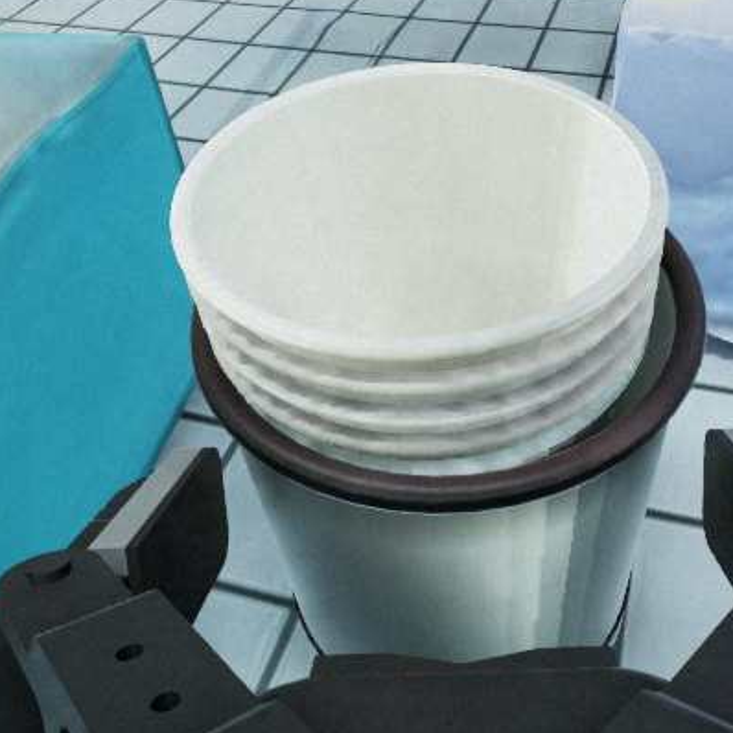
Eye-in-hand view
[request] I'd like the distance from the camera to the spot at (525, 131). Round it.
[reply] about 14 cm
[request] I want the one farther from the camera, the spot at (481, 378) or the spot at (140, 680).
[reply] the spot at (481, 378)
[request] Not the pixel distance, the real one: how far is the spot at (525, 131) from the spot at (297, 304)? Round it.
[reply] about 5 cm
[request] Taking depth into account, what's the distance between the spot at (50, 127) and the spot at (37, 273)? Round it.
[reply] about 3 cm
